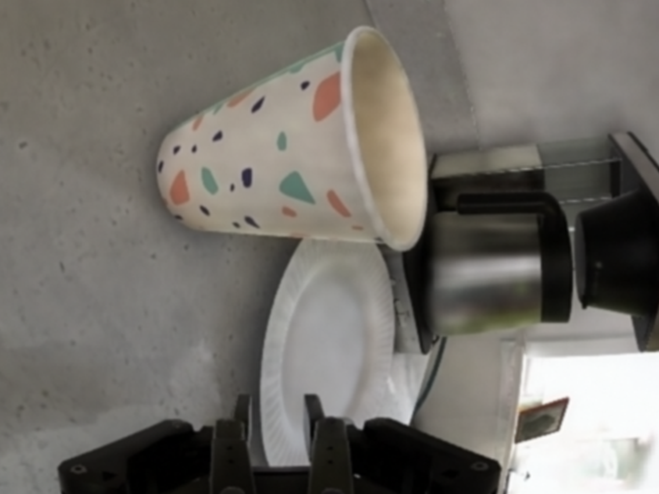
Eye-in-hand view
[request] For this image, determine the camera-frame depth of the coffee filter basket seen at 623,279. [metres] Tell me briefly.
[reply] Close to 0.316 metres.
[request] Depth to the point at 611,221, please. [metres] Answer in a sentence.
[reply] It's 0.331 metres away.
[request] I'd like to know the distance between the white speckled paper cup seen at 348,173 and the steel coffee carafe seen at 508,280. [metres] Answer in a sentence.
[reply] It's about 0.321 metres.
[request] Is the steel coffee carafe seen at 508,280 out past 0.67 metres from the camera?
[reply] No.
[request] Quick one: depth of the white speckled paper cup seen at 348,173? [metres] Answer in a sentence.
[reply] It's about 0.116 metres away.
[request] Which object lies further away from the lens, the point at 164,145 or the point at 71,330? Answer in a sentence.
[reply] The point at 164,145 is deeper.
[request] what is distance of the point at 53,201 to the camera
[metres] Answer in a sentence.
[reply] I'd estimate 0.124 metres.
